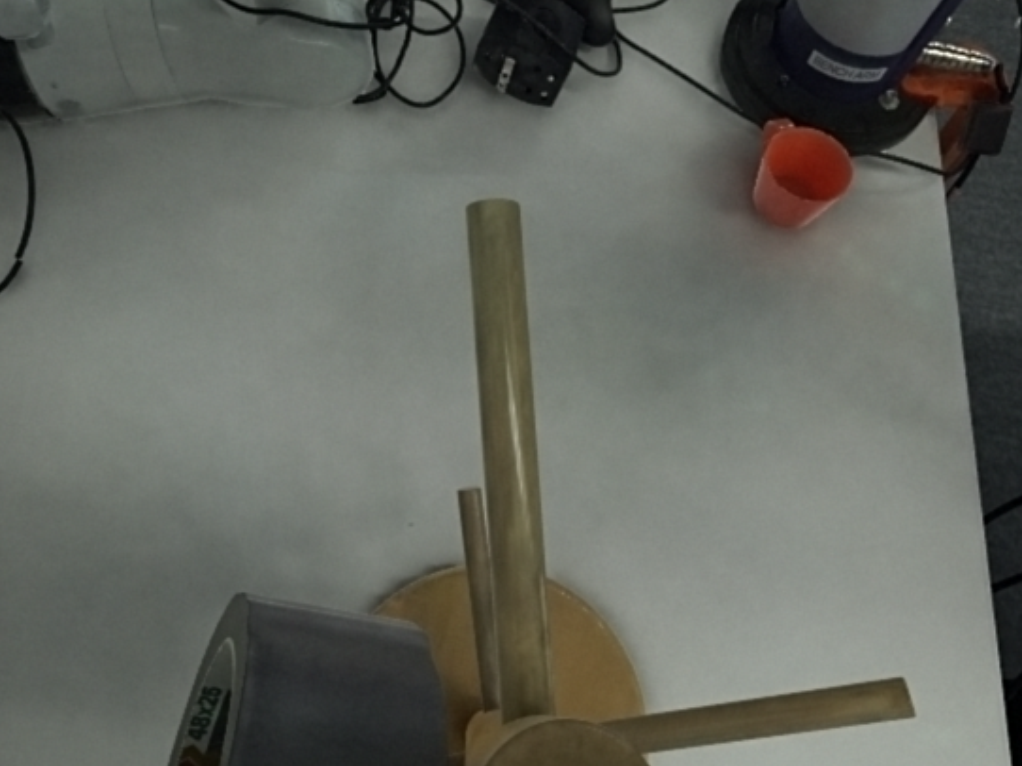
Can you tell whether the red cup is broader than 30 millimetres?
Yes.
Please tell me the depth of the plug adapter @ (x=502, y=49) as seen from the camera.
Its depth is about 523 millimetres.
